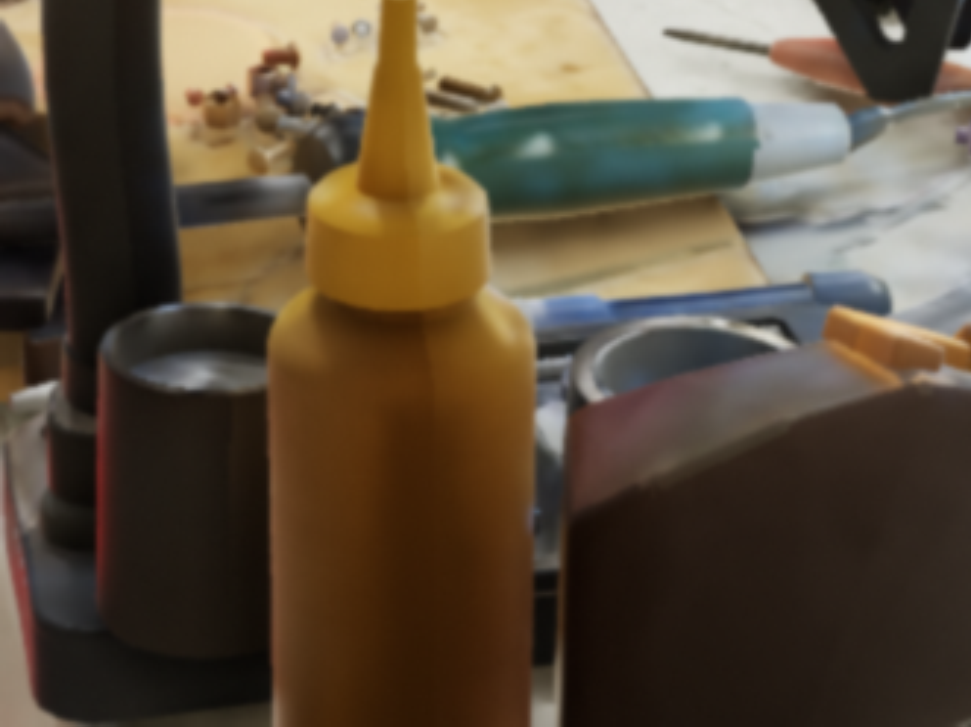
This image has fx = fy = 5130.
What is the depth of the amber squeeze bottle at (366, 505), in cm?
87.4
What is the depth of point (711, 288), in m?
1.099
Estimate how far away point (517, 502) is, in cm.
88.1
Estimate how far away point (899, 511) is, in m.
0.913
